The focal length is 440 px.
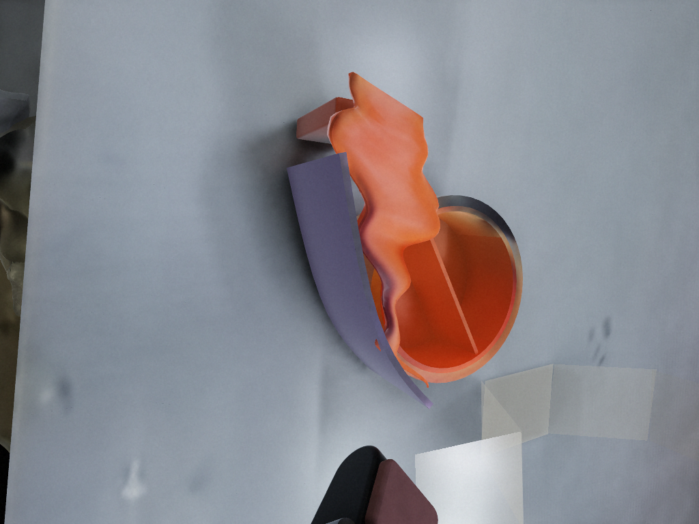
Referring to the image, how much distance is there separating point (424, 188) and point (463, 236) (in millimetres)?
69

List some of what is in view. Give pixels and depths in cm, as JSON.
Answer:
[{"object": "orange tape dispenser", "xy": [373, 277], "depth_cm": 19.3}]

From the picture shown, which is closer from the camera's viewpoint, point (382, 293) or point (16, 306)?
point (382, 293)

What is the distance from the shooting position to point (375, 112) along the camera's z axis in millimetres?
169

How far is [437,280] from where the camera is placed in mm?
219

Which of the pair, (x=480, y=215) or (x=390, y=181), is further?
(x=480, y=215)

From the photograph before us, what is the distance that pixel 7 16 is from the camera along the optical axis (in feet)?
2.58

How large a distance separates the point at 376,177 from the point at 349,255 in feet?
0.11

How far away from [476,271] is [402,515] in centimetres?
16.9

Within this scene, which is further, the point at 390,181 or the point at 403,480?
the point at 390,181

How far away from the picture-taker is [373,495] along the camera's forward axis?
10.3cm

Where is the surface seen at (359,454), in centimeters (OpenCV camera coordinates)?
(0.3, 5.2, 12.0)

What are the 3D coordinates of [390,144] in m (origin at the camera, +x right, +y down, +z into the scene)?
(0.016, -0.046, 0.174)

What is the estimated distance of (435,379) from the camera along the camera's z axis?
213mm

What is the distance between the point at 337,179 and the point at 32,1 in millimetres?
957

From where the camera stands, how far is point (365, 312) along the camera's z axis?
0.606 feet

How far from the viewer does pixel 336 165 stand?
16.7 centimetres

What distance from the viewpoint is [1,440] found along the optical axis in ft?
1.65
